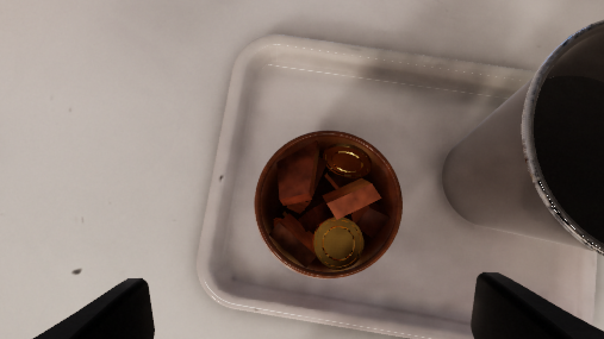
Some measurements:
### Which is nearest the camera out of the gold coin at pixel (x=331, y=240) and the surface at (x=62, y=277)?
the gold coin at pixel (x=331, y=240)

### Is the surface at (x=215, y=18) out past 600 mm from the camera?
no

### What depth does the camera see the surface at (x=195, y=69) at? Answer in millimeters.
271 mm

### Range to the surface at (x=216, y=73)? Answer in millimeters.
271 mm

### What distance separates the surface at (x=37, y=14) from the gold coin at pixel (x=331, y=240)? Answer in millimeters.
260 mm

